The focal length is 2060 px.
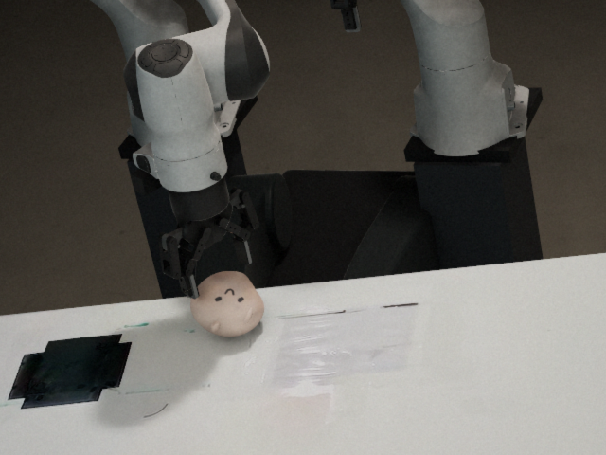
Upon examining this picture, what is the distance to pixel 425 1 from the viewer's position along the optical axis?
307.9 cm

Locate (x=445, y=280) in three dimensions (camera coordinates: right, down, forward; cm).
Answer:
(19.0, 7.0, 275.7)

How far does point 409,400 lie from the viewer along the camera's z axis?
2.536 m

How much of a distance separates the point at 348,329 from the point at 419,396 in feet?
0.638

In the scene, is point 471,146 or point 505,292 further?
point 471,146

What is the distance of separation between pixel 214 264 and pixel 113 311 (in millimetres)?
427

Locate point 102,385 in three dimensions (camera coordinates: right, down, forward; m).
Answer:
(-0.261, 0.206, 2.692)

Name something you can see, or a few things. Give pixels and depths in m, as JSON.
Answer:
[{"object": "round toy", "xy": [217, 315], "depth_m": 2.688}]

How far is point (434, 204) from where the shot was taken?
3.244 m

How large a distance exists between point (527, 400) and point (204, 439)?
39.9 cm

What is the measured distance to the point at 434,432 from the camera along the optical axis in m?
2.470

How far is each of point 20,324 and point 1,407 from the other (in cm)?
19.7

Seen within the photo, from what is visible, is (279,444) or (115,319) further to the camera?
(115,319)

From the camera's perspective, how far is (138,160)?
2.647 meters

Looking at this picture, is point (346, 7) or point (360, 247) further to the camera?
point (360, 247)

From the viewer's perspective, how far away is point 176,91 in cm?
251.6

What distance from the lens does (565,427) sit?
243.2 cm

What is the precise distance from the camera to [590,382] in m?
2.499
